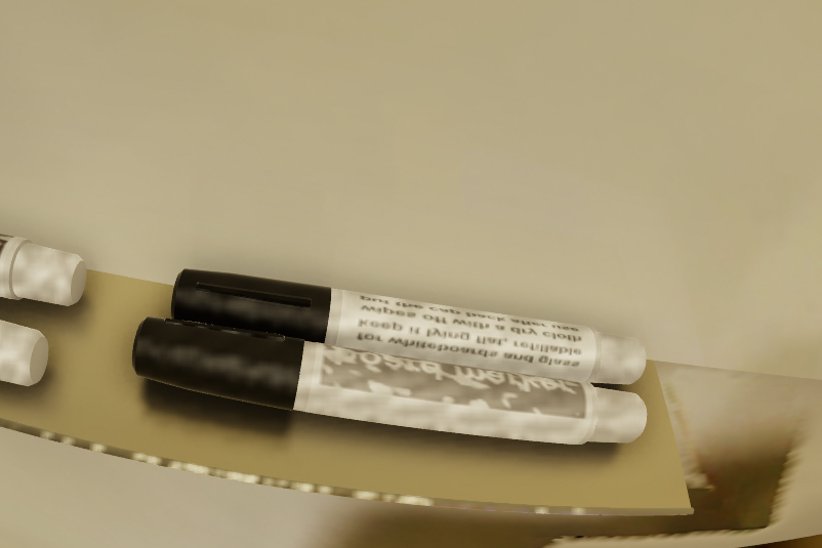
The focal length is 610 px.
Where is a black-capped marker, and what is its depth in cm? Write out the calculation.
Position in the image: (395, 389)
Edge pixels: (467, 434), (476, 367)
Apparent size = sqrt((476 - 467)^2 + (434 - 367)^2) = 68 px
Actual size ≈ 1.7 cm
Distance from the camera = focal length * actual size / apparent size = 610 * 1.7 / 68 = 15.2 cm
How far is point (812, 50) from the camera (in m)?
0.108
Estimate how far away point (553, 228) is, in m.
0.151
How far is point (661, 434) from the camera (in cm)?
16.7
